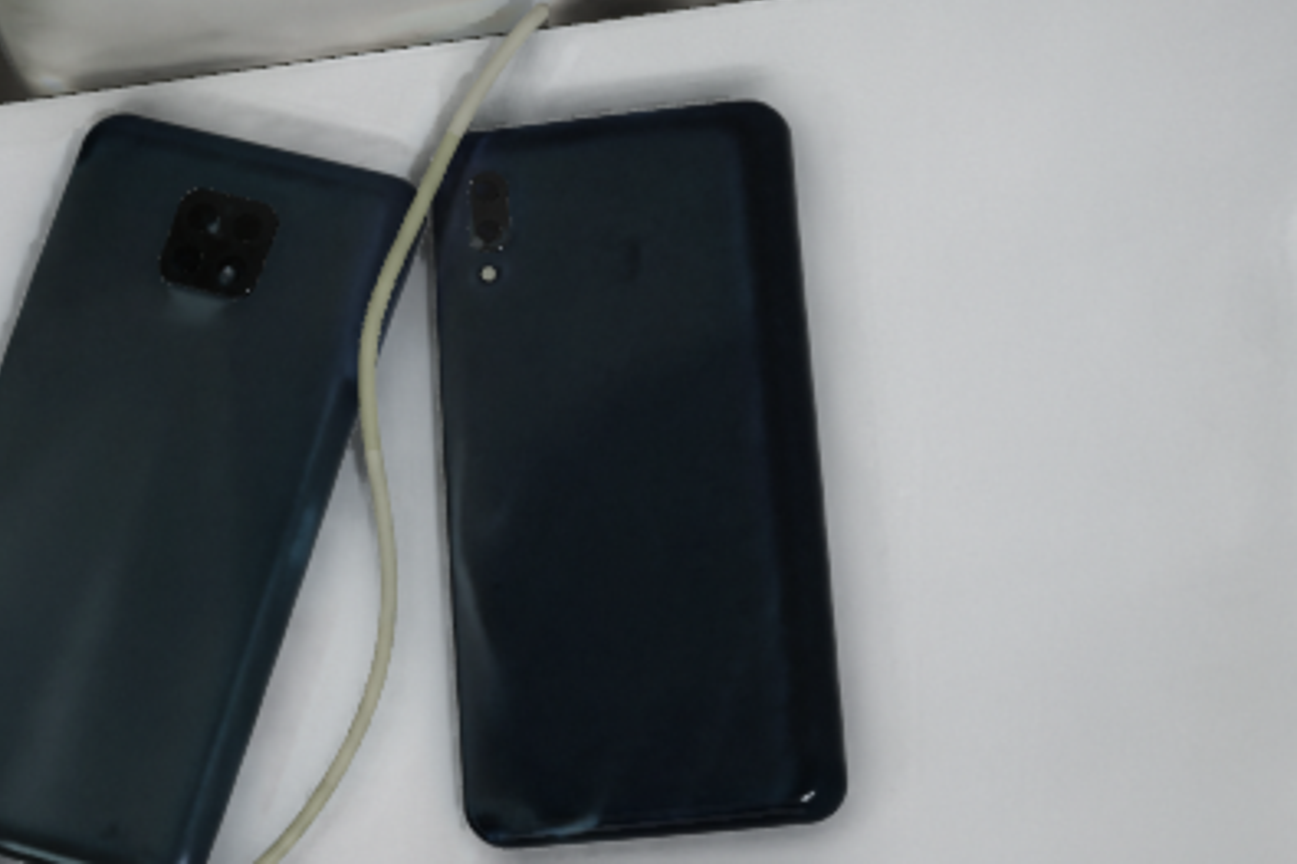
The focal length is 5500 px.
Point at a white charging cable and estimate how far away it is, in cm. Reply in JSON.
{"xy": [372, 458], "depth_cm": 116.9}
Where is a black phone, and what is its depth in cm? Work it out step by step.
Position in the image: (625, 530)
Opposite edges: (599, 115), (659, 837)
Span in pixels = sqrt((659 - 599)^2 + (837 - 115)^2) = 724 px
Real span ≈ 15.9 cm
Distance from the camera = focal length * real span / span in pixels = 5500 * 15.9 / 724 = 120.8 cm
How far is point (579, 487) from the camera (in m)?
1.162
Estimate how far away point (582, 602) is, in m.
1.154
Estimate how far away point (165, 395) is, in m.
1.176
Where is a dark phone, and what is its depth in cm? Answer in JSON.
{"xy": [50, 606], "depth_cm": 116.4}
